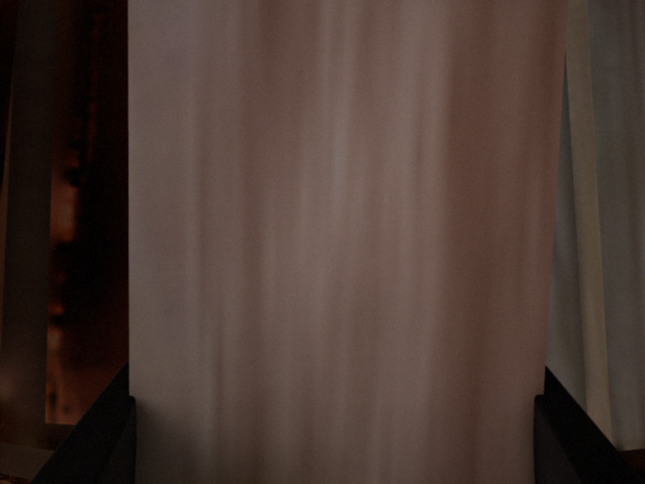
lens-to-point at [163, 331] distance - 11.5 centimeters
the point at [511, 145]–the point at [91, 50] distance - 15.8 centimeters
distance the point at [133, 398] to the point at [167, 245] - 2.7 centimeters
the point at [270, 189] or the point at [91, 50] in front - the point at [270, 189]
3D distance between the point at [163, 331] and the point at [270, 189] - 3.1 centimeters
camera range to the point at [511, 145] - 11.2 centimeters
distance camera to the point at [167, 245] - 11.3 centimeters
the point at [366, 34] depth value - 11.0 centimeters
